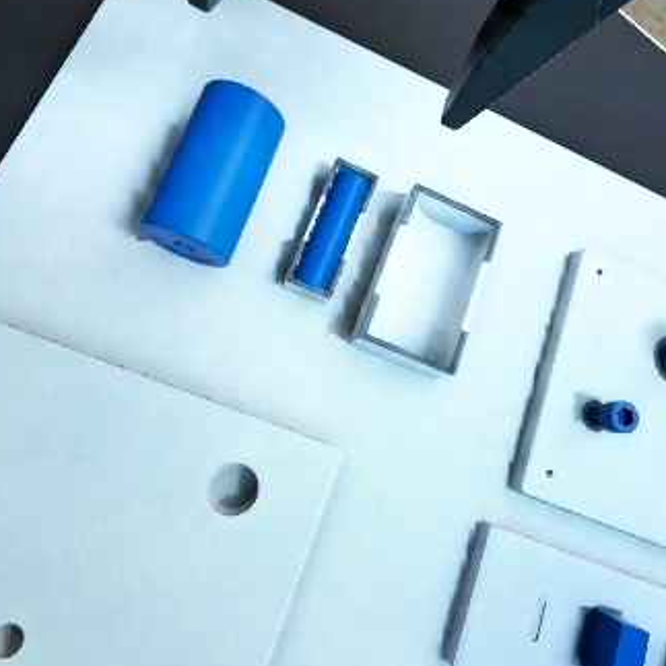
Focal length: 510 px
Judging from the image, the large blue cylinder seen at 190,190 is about six centimetres long.
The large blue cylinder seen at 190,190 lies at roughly seventeen centimetres from the camera.
